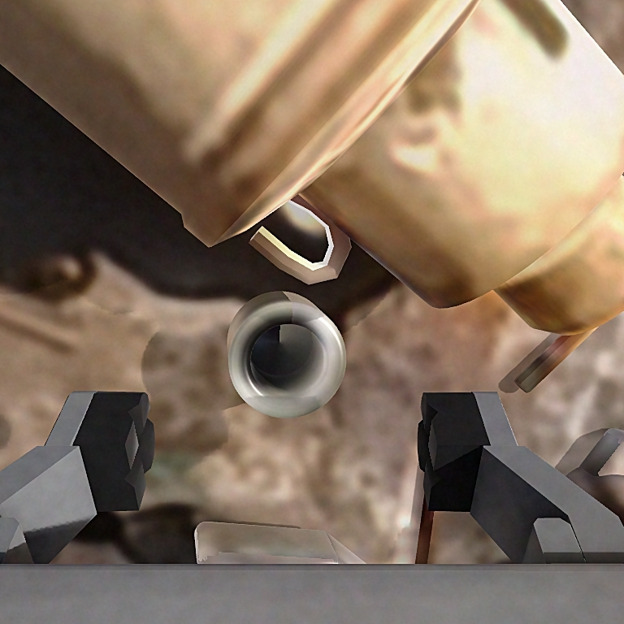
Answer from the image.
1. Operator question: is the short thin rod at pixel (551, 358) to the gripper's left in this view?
Nope
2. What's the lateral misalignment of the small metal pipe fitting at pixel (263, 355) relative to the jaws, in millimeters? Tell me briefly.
Close to 8 millimeters left.
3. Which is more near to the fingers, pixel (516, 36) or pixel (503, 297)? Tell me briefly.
That's pixel (503, 297).
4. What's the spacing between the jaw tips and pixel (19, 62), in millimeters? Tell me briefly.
I'd put it at 81 millimeters.
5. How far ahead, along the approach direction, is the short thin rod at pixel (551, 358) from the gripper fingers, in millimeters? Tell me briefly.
Estimated 54 millimeters.
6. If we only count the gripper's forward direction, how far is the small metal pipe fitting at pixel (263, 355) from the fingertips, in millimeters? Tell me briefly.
Something like 47 millimeters.
